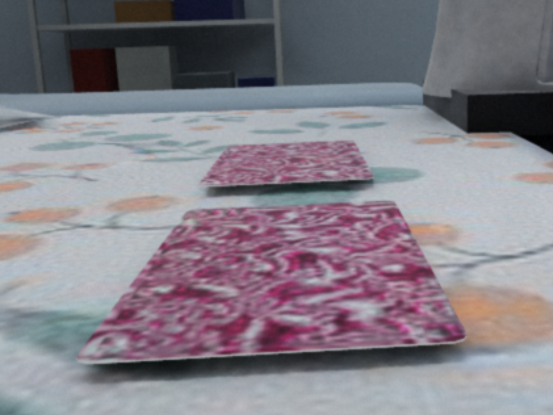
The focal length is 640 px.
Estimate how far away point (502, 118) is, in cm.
32.7
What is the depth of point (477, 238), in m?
0.152
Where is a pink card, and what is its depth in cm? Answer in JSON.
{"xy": [201, 279], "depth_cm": 12.1}
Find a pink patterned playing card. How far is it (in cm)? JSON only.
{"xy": [255, 171], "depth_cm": 22.5}
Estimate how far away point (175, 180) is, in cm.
23.2
